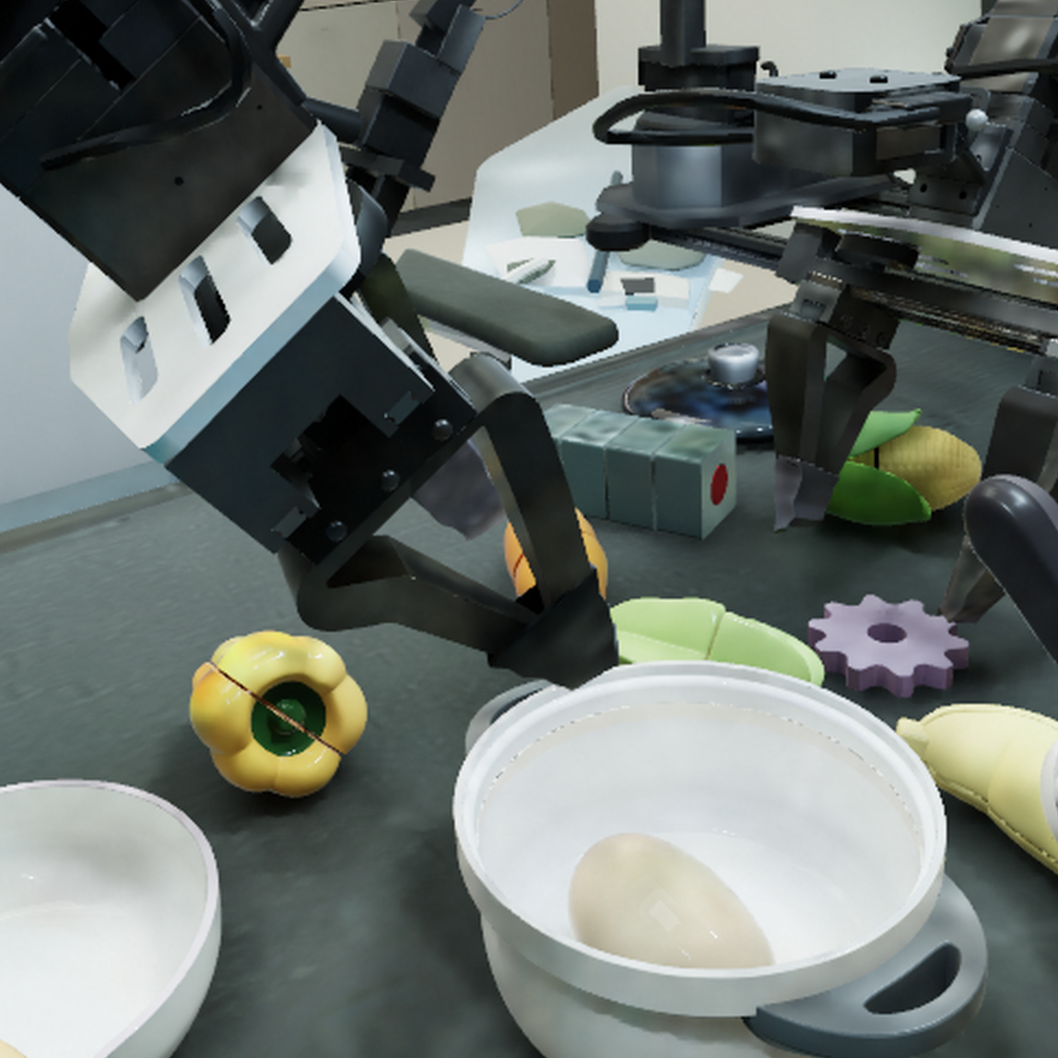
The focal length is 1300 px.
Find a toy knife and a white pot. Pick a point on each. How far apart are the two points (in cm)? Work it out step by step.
Toy knife: pixel (1017, 541), depth ~ 24.0 cm
White pot: pixel (882, 978), depth ~ 27.1 cm
Difference in the image plane ~ 9.6 cm
Depth difference = 27.1 - 24.0 = 3.1 cm
Distance = sqrt(difference in the image plane**2 + depth difference**2) = sqrt(9.6**2 + 3.1**2) = 10.1 cm
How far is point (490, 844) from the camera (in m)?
0.345
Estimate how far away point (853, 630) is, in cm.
46.5
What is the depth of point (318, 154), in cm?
22.4
